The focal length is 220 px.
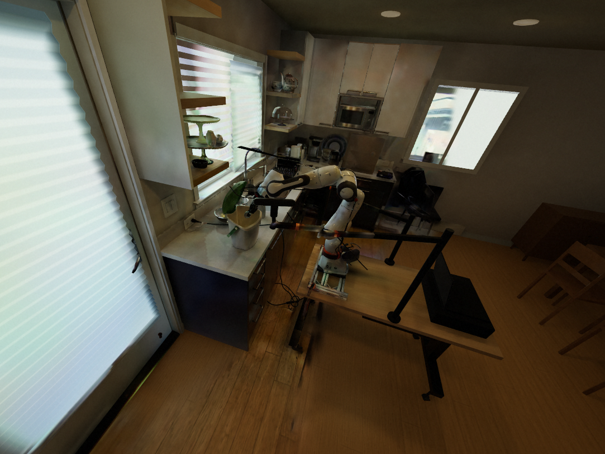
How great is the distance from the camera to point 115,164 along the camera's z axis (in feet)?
3.375

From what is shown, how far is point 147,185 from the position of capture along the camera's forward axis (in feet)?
3.853

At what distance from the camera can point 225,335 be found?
5.656ft

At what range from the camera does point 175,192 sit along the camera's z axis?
139.8cm

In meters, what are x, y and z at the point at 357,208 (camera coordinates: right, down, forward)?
(0.309, -0.104, 1.338)

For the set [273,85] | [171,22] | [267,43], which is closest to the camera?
[171,22]

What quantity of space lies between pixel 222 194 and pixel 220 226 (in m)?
0.439

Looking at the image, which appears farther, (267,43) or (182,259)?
(267,43)

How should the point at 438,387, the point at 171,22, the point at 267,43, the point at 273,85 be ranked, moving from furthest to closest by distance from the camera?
the point at 273,85 > the point at 267,43 > the point at 438,387 > the point at 171,22

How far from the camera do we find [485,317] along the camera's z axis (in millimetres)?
1386

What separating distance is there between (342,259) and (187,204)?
1.203 meters

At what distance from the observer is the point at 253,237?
1.477 m

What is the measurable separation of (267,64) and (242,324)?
260.1cm

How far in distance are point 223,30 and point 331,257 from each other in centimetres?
176.0

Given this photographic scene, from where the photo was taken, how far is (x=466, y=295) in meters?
1.520

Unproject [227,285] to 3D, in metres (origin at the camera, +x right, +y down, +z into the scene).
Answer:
(-0.505, 0.391, 1.396)

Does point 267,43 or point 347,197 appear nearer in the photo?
point 347,197

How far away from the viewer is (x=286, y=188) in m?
1.245

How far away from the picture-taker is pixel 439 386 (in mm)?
1653

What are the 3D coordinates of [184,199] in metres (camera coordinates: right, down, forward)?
(-0.853, -0.190, 1.506)

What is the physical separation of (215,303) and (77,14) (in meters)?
1.547

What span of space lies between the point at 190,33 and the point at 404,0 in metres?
1.587

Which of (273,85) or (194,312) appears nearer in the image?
(194,312)
